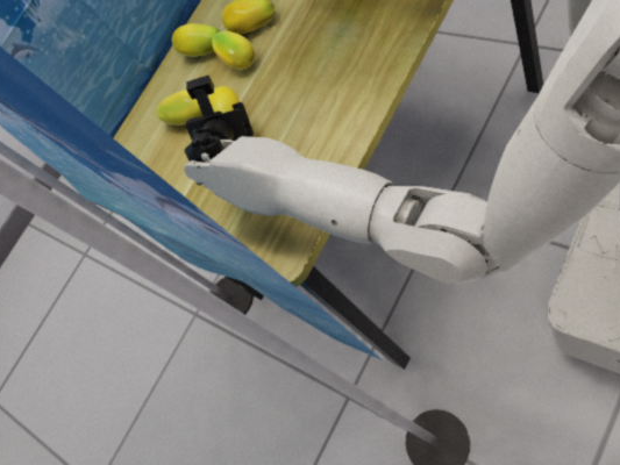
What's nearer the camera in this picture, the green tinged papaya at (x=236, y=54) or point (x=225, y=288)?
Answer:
The green tinged papaya at (x=236, y=54)
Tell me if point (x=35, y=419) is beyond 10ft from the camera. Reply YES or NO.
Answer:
NO
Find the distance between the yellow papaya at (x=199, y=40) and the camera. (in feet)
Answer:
4.4ft
